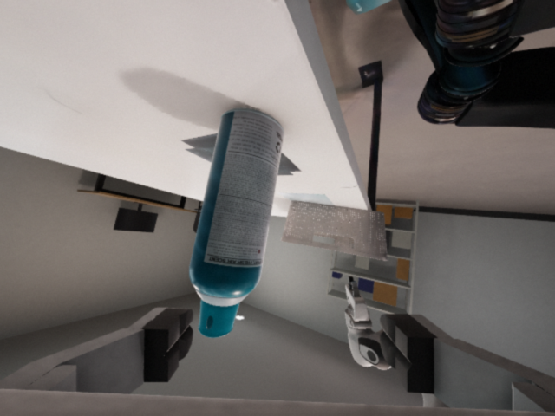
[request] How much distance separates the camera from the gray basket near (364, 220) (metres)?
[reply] The camera is 0.529 metres from the gray basket near (364, 220).
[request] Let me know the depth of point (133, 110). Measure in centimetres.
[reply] About 20.2 centimetres.
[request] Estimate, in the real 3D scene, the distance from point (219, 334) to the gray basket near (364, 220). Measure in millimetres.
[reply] I'd say 475 millimetres.
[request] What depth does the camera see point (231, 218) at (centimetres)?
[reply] Its depth is about 15.3 centimetres.
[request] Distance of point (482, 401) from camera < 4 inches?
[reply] yep
